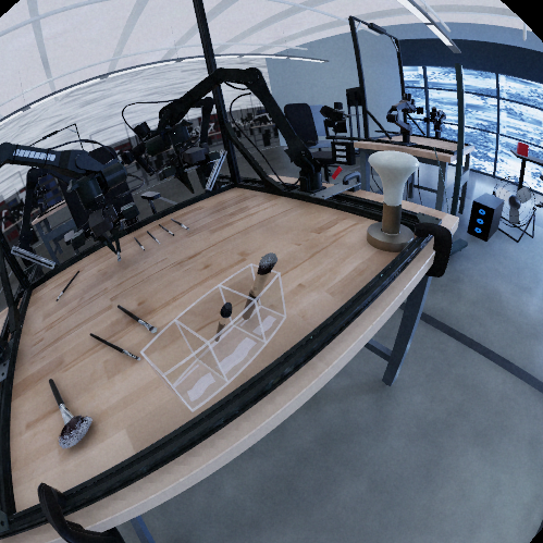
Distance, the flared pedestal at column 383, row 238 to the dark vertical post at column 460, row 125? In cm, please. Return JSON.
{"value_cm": 153.2}
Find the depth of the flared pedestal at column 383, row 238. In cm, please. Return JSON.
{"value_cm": 45.3}
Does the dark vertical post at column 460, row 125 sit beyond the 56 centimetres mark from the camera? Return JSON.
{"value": true}
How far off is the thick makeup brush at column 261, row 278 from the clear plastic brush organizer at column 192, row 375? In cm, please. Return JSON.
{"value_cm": 12.1}
